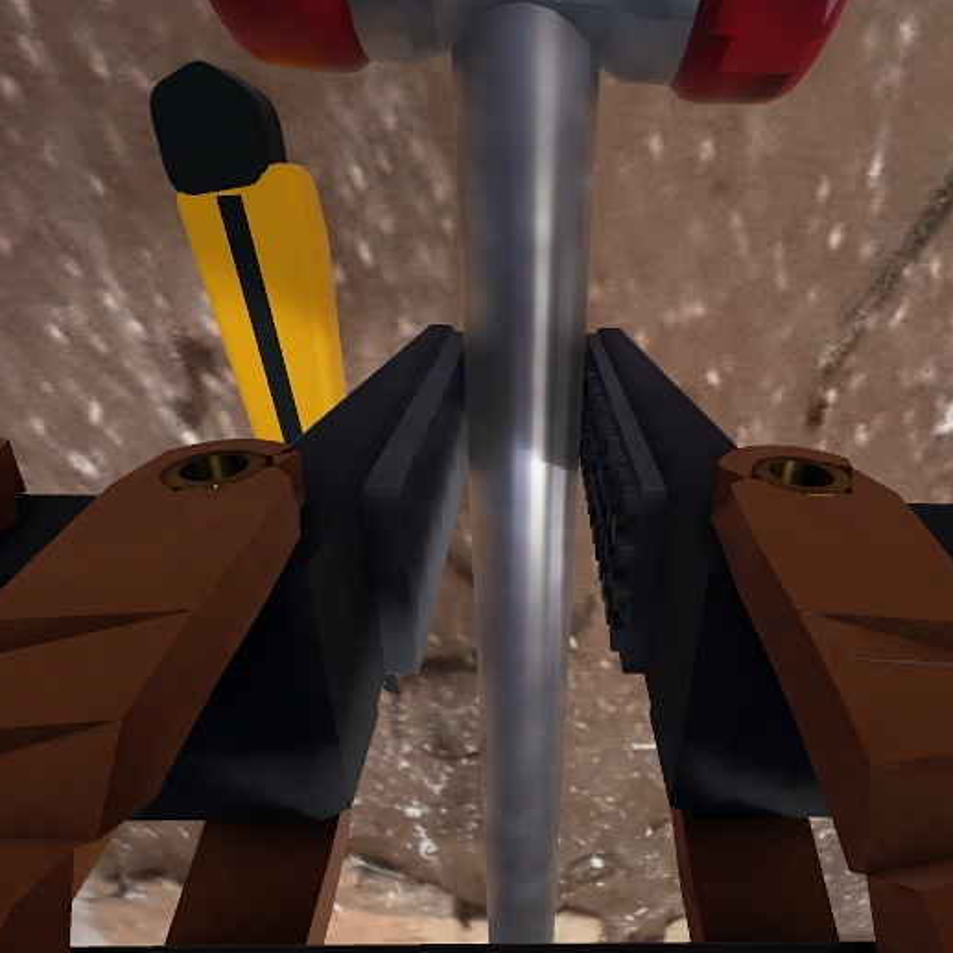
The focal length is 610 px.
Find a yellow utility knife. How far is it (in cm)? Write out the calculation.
Location: (284, 260)
Opposite edges: (198, 267), (324, 224)
Span in the image = sqrt((324 - 198)**2 + (267 - 224)**2) = 133 px
Actual span ~ 2.6 cm
Depth = focal length * actual span / span in the image = 610 * 2.6 / 133 = 11.9 cm
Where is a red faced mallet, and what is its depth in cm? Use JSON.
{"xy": [522, 576], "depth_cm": 10.4}
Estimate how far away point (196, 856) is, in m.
0.04
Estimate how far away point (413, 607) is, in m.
0.06
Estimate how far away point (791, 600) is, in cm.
2.7
